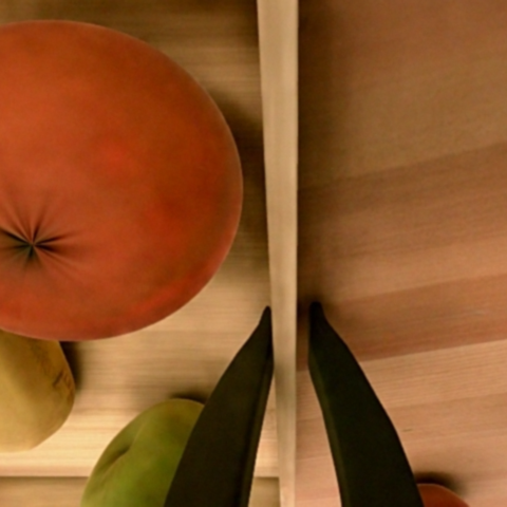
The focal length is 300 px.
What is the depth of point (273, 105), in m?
0.07
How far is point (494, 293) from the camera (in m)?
0.14
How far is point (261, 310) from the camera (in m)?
0.15
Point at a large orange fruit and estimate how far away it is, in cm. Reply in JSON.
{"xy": [98, 231], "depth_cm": 5.4}
